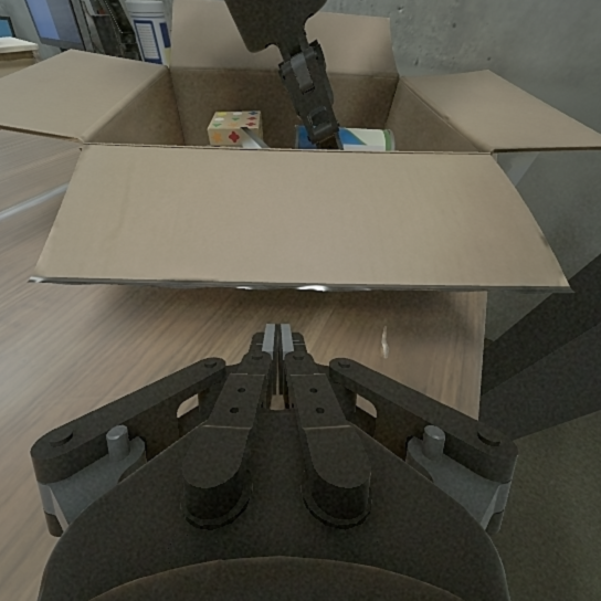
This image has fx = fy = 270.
If the gripper were to line up with the brown cardboard box at x=239, y=235, would it shift left or right? Answer: Left.
What distance is the brown cardboard box at x=239, y=235 from the camera at? Answer: About 153 millimetres.
Which way, and how far, should the hand shift sideways to be centered on pixel x=404, y=85? Answer: Right 147 millimetres.
vertical offset of pixel x=404, y=85 from the tool axis in the gripper's frame? Answer: Up 222 millimetres.
Distance, please: fingertips to pixel x=197, y=176. Answer: About 117 millimetres.
How far ahead along the tool axis is pixel x=404, y=85 from the TCP? Answer: About 212 millimetres.
Please tell me how far I should go up or down in the tool frame to center on the brown cardboard box at x=239, y=235. Answer: Up 60 millimetres.
